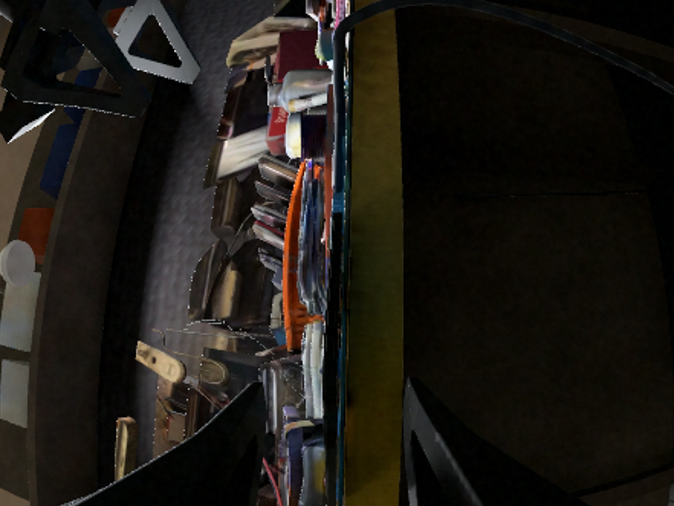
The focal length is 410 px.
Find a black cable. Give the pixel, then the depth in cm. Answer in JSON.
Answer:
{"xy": [340, 35], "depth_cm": 15.5}

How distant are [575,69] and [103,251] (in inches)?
44.01

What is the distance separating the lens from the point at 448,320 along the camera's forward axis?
2.148 ft

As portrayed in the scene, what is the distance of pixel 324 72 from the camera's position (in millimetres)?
485

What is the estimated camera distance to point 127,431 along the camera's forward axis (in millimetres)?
433

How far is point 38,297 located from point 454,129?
0.790 m

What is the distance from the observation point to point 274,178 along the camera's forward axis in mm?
594

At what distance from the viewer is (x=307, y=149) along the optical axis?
29.2 cm

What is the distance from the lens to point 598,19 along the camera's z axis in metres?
0.811

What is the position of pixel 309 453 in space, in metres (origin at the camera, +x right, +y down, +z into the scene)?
(-0.026, 0.187, 0.349)

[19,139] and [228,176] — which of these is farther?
[19,139]

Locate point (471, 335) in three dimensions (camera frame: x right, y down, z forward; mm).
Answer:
(224, 140, 646)

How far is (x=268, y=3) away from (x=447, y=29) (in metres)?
0.643

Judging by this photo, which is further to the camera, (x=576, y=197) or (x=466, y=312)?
(x=576, y=197)

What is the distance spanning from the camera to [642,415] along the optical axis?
589mm

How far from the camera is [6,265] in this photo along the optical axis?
0.373m

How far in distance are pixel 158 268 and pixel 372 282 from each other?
61.3cm

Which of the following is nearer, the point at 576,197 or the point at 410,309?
the point at 410,309
